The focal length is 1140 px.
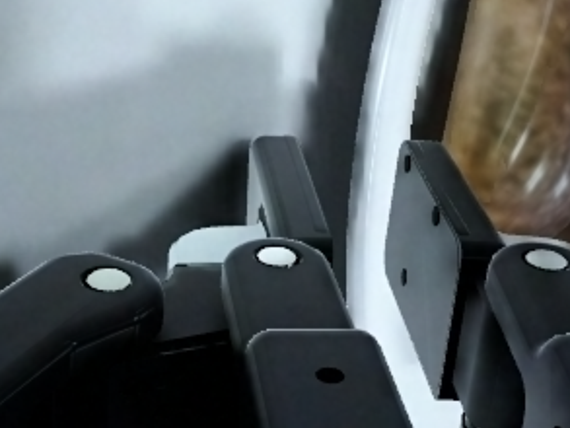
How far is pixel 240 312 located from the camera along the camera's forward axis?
0.373ft

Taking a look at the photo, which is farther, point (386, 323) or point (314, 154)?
point (386, 323)

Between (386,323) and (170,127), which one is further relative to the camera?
(386,323)

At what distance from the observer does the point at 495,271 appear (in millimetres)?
128

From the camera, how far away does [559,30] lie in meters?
0.20

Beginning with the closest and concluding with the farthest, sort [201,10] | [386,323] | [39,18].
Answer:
[39,18]
[201,10]
[386,323]

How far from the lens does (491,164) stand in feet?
0.68

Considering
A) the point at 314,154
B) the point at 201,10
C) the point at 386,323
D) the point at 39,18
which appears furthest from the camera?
the point at 386,323

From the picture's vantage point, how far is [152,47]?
5.55 inches

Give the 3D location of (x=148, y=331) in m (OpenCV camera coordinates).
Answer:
(-0.014, 0.012, 0.115)

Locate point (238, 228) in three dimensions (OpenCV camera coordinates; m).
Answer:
(-0.006, 0.002, 0.141)

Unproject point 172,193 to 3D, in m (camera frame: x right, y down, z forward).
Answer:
(-0.015, -0.003, 0.154)

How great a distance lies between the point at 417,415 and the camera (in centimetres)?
24.2

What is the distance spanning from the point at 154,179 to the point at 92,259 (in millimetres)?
31

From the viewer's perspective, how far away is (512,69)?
20.6 centimetres

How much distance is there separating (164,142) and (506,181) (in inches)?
3.26

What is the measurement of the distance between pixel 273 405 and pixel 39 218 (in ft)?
0.16

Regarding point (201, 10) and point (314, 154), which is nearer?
point (201, 10)

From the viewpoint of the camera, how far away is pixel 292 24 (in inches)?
6.69

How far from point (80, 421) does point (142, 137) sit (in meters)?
0.04

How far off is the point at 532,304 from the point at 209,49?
5.8 cm

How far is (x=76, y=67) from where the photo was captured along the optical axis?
12.9cm
